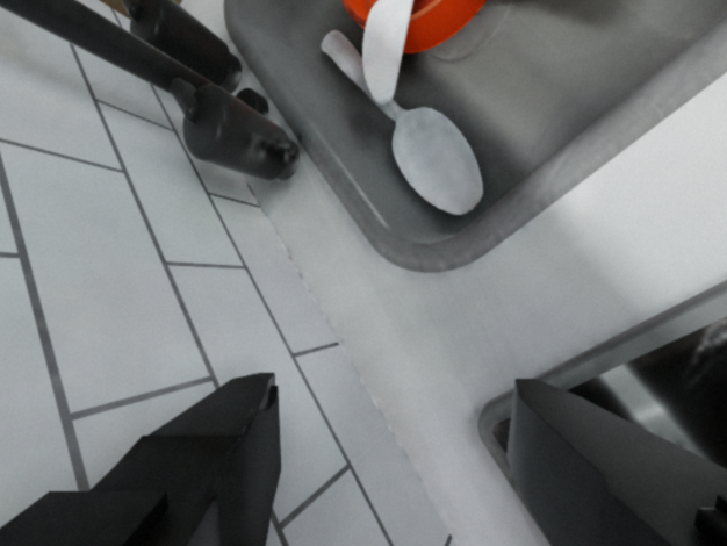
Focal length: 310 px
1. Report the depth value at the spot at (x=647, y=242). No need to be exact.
10 cm.
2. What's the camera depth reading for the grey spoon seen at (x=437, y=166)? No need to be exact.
19 cm.
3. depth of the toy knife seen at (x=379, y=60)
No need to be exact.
17 cm.
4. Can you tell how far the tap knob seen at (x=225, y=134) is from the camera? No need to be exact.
14 cm.
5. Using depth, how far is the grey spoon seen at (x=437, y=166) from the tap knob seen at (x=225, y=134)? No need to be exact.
11 cm.
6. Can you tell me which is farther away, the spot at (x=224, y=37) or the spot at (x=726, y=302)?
The spot at (x=224, y=37).
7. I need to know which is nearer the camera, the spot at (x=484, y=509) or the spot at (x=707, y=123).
The spot at (x=707, y=123).
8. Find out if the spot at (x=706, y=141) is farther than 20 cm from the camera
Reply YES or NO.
NO.
